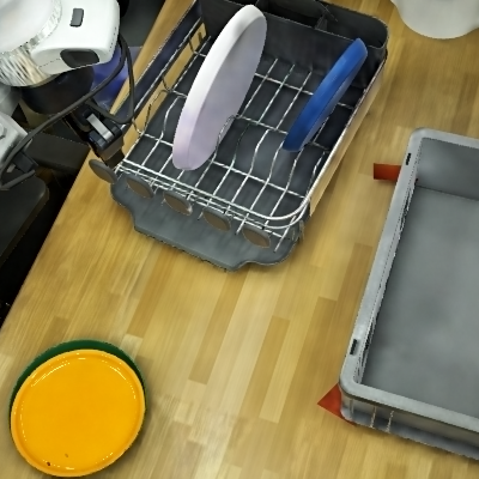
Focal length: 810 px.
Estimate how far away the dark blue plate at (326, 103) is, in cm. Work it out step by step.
True size ≈ 17.5 cm
Opposite edges: (288, 150), (363, 43)
Size in pixels = √((363 - 288)² + (150 - 43)²) = 131 px
Depth = focal length × true size / size in pixels = 810 × 17.5 / 131 = 108.2 cm
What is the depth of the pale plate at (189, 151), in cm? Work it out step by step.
True size ≈ 23.4 cm
Opposite edges: (180, 168), (259, 9)
Size in pixels = √((259 - 180)² + (168 - 9)²) = 178 px
Depth = focal length × true size / size in pixels = 810 × 23.4 / 178 = 106.5 cm
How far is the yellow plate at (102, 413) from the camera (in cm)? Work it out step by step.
True size ≈ 17.8 cm
Opposite edges: (11, 413), (144, 413)
Size in pixels = 144 - 11 = 133 px
Depth = focal length × true size / size in pixels = 810 × 17.8 / 133 = 108.4 cm
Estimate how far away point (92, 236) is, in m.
1.212
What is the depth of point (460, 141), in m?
1.098
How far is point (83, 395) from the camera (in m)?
1.081
